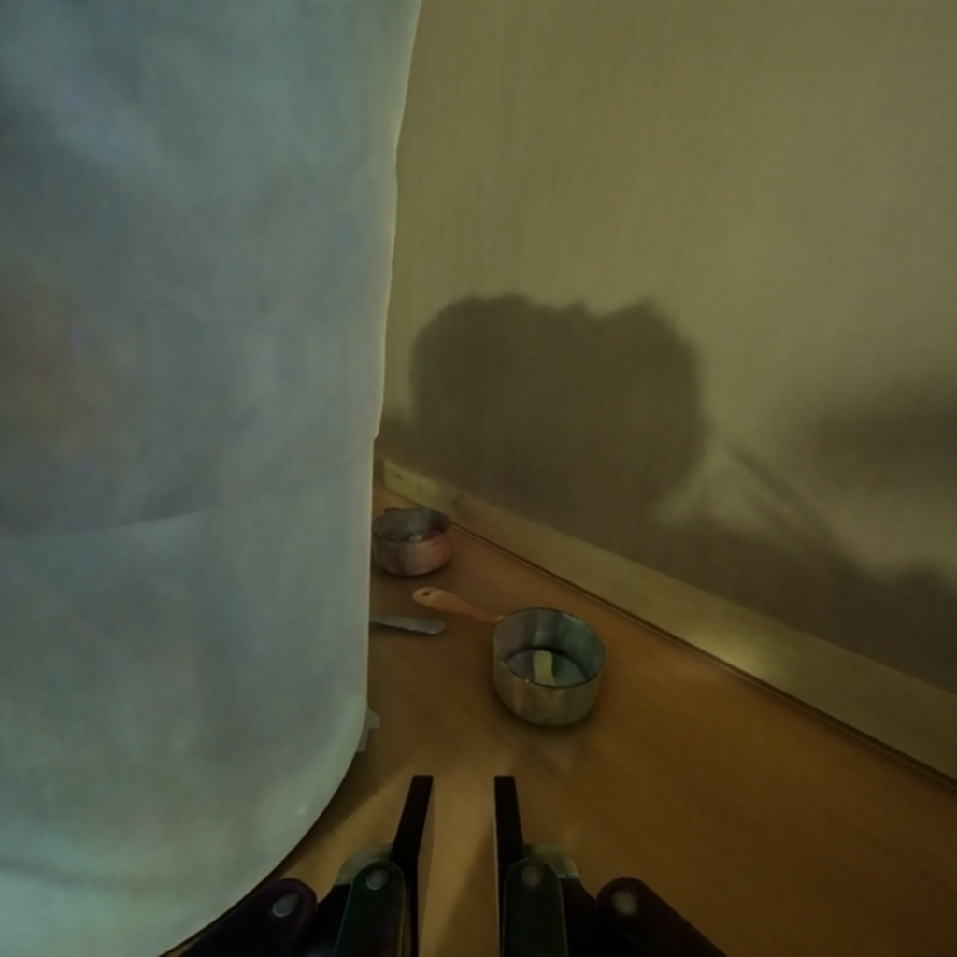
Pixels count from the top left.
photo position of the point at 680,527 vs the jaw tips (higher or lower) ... higher
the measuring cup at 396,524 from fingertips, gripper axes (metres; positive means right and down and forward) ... [-0.075, -0.097, +0.245]
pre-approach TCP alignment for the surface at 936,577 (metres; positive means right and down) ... [+0.209, -0.069]
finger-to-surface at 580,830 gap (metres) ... 0.070
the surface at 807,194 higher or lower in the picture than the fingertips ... higher
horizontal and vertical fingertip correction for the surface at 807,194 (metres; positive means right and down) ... [+0.162, -0.248]
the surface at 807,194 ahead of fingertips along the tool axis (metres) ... 0.025
